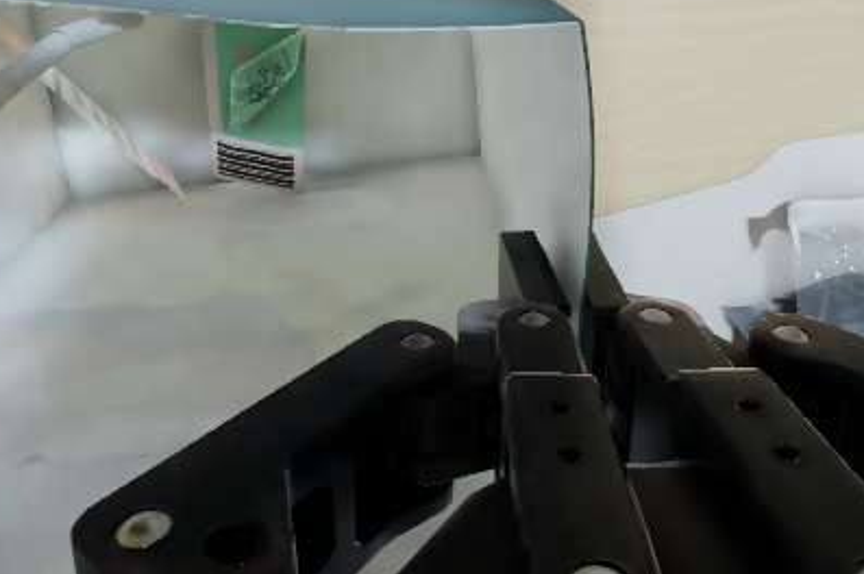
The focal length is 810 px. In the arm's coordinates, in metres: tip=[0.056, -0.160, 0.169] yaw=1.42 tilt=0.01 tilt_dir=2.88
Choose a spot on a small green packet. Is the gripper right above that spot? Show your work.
Small green packet: at (268, 75)
Spot straight below the gripper: (463, 77)
Gap right in the image ≈ -0.080 m
Gap up in the image ≈ 0.017 m
Image right, in the arm's axes = (cos(yaw), sin(yaw)) = (cos(1.42), sin(1.42)) = (0.150, 0.989)
Image up, in the arm's axes = (-sin(yaw), cos(yaw)) = (-0.989, 0.150)
Move = gap right · image right + gap up · image up = -0.080 · (0.150, 0.989) + 0.017 · (-0.989, 0.150) = (-0.029, -0.077) m
Target = tip + move = (0.056, -0.160) + (-0.029, -0.077) = (0.027, -0.237) m
Distance to move = √((-0.029)² + (-0.077)²) = 0.082 m
Lined up (within 0.02 m)? 0.082 ≥ 0.02, so no
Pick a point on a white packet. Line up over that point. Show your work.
White packet: at (101, 125)
Spot straight below the gripper: (463, 77)
Gap right in the image ≈ -0.155 m
Gap up in the image ≈ -0.007 m
Image right, in the arm's axes = (cos(yaw), sin(yaw)) = (cos(1.42), sin(1.42)) = (0.150, 0.989)
Image up, in the arm's axes = (-sin(yaw), cos(yaw)) = (-0.989, 0.150)
Move = gap right · image right + gap up · image up = -0.155 · (0.150, 0.989) + (-0.007) · (-0.989, 0.150) = (-0.016, -0.154) m
Target = tip + move = (0.056, -0.160) + (-0.016, -0.154) = (0.040, -0.314) m
Distance to move = √((-0.016)² + (-0.154)²) = 0.155 m
Lined up already (within 0.02 m)? 0.155 ≥ 0.02, so no
